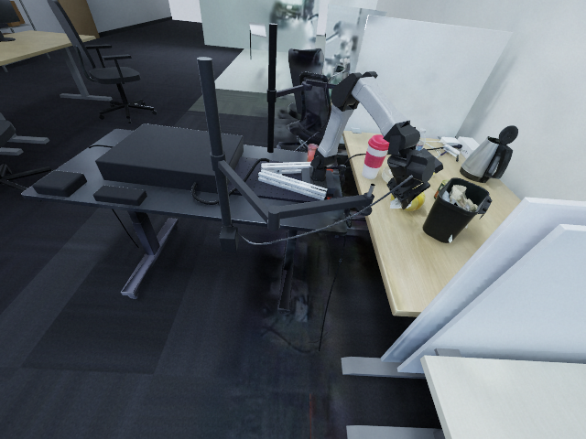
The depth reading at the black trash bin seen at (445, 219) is 82.1 cm.
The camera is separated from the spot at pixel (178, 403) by 109.5 cm.
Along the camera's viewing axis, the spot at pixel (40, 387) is 109.8 cm out.
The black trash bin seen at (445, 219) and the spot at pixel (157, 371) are 139.6 cm apart.
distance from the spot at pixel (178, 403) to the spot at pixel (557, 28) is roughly 236.9 cm
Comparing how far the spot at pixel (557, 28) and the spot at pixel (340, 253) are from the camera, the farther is the spot at pixel (340, 253).
